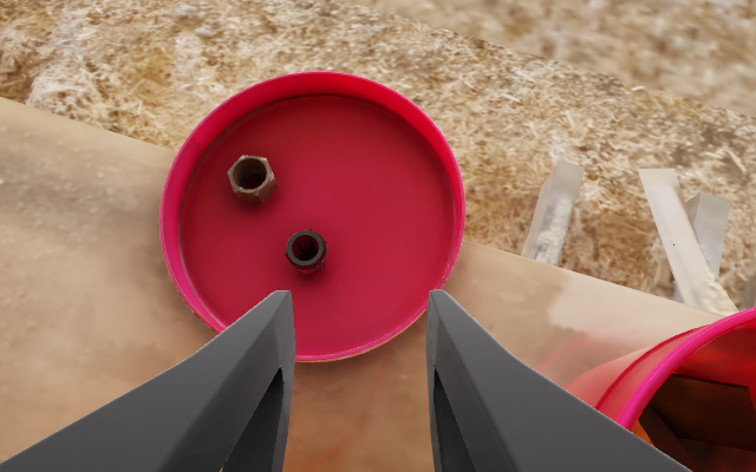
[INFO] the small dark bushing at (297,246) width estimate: 15 mm
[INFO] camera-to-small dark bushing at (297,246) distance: 222 mm
